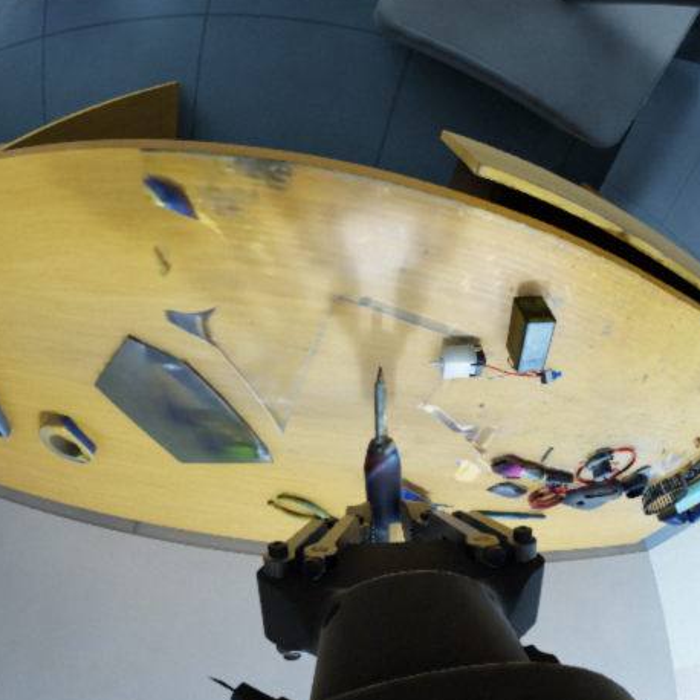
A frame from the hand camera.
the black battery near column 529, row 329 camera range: 19.5 cm
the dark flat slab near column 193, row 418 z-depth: 28.3 cm
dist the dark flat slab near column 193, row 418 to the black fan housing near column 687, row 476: 56.8 cm
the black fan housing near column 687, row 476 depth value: 34.8 cm
